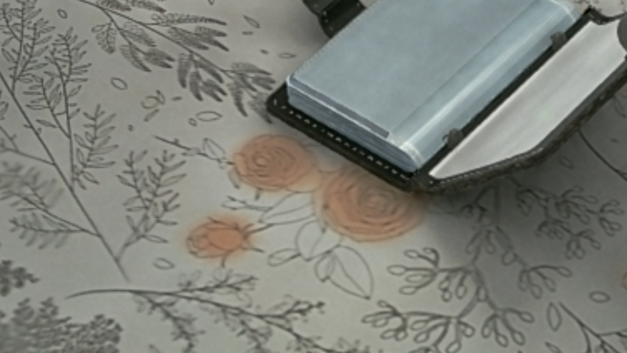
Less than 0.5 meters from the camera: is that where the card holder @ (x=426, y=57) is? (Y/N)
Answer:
N
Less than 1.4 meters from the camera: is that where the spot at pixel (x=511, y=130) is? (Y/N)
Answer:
Y
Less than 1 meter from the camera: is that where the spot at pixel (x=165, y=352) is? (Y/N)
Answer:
Y
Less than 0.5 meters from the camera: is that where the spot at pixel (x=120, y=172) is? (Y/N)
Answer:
N
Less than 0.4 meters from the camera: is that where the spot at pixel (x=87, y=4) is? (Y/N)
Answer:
N
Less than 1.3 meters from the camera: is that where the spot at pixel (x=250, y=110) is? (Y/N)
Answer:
Y
